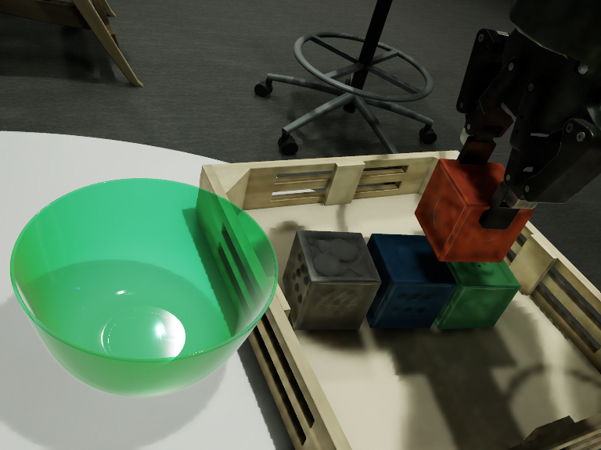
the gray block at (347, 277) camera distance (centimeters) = 39.1
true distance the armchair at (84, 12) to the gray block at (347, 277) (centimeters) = 181.0
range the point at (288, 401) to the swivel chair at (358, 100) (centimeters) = 181.1
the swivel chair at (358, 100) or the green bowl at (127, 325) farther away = swivel chair
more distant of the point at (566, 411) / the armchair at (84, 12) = armchair at (84, 12)
